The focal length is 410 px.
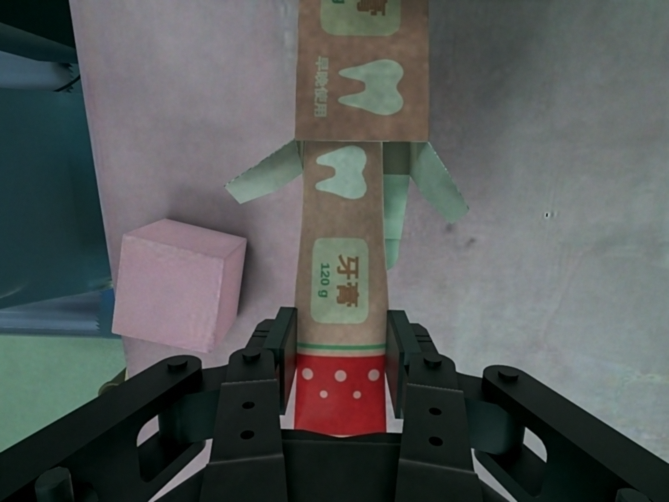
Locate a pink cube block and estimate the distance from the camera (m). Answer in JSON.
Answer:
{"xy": [194, 270], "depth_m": 0.272}

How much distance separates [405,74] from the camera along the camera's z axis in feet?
0.462

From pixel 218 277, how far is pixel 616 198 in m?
0.299

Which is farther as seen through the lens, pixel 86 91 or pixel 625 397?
pixel 625 397

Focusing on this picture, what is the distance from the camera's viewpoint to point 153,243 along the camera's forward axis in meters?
0.268

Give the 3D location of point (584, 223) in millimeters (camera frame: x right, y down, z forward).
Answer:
(193, -22, 317)

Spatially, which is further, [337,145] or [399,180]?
[399,180]

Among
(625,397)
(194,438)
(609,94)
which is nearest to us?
(194,438)

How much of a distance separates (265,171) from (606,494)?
0.126m

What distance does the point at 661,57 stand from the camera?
28.6 centimetres

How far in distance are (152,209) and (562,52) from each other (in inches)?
12.79

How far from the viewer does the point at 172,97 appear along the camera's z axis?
30.4cm

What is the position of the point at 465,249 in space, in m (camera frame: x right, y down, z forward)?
(0.104, -0.001, 0.325)

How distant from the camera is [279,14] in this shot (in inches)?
11.32

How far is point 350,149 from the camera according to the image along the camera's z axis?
14.3cm

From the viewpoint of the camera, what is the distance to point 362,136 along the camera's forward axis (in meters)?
0.138

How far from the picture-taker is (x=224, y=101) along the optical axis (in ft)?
0.995

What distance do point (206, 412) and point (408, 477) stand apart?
6.3 cm
